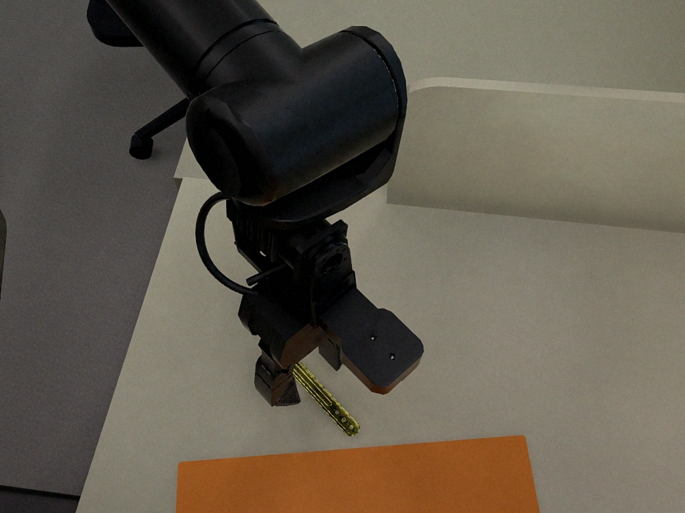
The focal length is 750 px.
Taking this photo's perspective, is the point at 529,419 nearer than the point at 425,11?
Yes

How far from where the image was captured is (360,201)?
0.89 meters

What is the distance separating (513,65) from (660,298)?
0.36m

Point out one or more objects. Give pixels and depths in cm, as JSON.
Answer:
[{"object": "gold metal bar", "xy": [322, 401], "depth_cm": 76.2}]

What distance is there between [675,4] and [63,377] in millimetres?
1323

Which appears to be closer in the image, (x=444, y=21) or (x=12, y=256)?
(x=444, y=21)

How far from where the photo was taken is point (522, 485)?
0.72m

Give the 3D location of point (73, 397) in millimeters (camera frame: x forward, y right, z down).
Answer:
(1555, -558, 292)

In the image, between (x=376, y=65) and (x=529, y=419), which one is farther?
(x=529, y=419)

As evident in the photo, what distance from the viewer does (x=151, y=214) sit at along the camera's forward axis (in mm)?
1777

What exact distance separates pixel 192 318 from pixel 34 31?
1607 millimetres

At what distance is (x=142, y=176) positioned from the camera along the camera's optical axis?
1.83m

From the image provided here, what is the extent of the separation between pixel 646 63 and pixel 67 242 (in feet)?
4.27

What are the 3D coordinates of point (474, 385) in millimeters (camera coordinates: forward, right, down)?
(770, 135, 132)

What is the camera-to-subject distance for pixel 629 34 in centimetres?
101.0

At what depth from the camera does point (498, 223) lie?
0.87 meters

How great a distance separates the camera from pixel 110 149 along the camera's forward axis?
73.81 inches

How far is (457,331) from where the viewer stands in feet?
2.62
